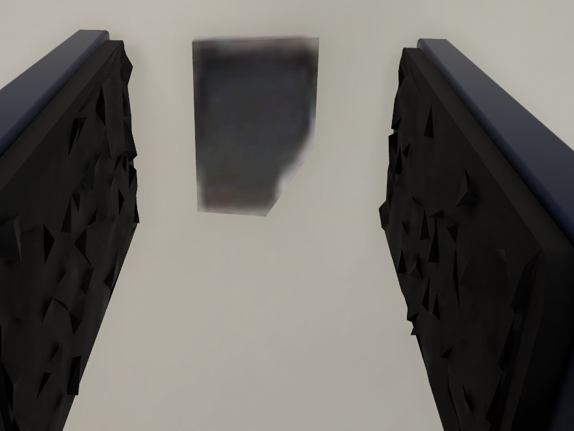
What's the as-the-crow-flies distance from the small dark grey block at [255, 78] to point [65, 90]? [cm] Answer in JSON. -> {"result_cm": 3.0}
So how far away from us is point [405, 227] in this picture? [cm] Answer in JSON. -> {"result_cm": 7.9}
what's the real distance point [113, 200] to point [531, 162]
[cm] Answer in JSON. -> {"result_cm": 4.7}
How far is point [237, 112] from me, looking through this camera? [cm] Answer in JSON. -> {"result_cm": 9.1}
